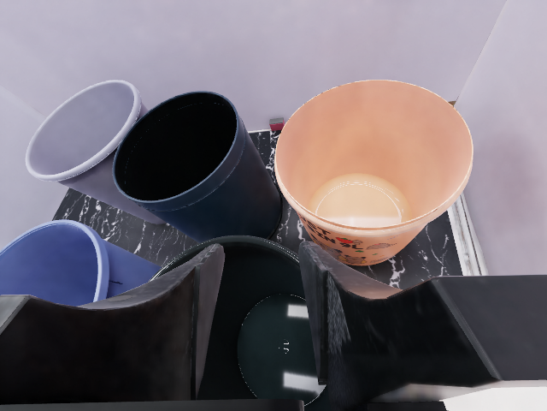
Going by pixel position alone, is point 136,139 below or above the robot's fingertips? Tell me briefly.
In the frame, point 136,139 is above the robot's fingertips.
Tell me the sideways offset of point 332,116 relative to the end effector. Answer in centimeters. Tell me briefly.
Close to 11.2 centimetres to the right.
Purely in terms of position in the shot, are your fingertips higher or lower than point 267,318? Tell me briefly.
The fingertips are higher in the shot.
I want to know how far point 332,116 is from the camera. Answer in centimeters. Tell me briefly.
That's 41.1 centimetres.
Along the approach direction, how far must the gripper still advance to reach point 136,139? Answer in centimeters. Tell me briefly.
It's 30.9 centimetres.
